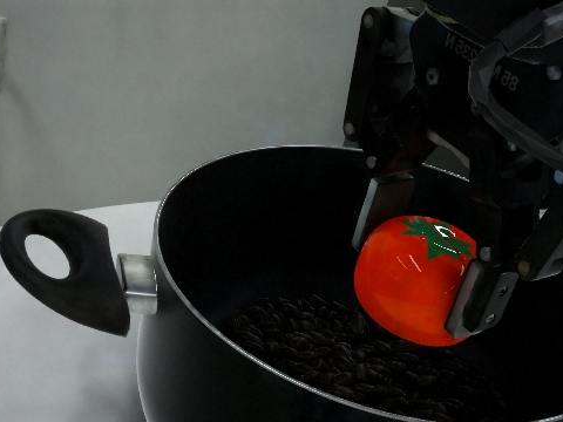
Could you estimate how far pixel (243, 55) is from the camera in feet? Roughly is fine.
5
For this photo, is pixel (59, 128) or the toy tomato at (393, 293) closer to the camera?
toy tomato at (393, 293)
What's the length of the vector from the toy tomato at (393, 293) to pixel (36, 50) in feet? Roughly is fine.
4
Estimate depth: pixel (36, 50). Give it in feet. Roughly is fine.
5
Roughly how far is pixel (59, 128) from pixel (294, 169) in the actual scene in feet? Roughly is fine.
3
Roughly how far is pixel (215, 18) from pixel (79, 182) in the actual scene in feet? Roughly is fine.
1
